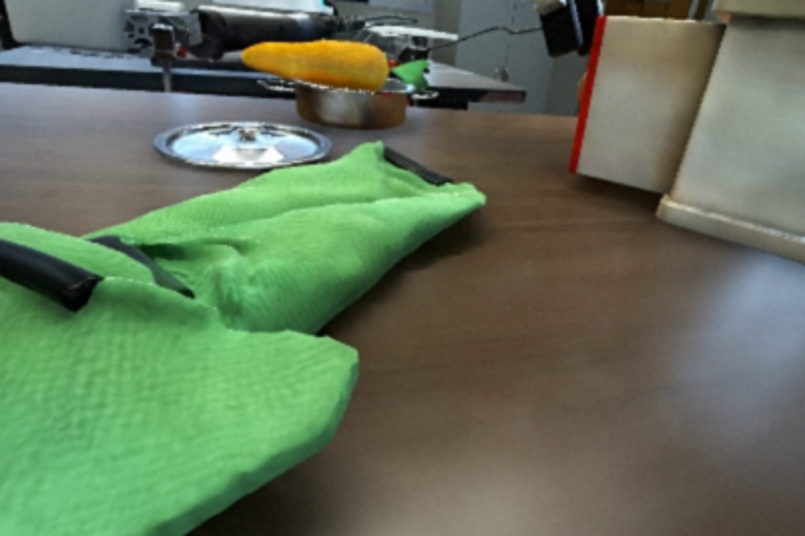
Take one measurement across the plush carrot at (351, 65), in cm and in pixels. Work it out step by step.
Actual size: about 14.6 cm
Endpoints: (241, 56), (421, 72)
Apparent size = sqrt((421 - 241)^2 + (72 - 56)^2) = 181 px
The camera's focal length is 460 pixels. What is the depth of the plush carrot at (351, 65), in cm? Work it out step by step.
Depth = focal length * actual size / apparent size = 460 * 14.6 / 181 = 37.1 cm
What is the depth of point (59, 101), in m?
0.335
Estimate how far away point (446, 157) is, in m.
0.316
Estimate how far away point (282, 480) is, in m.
0.091
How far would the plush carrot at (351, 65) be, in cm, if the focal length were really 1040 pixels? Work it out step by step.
Depth = focal length * actual size / apparent size = 1040 * 14.6 / 181 = 83.9 cm
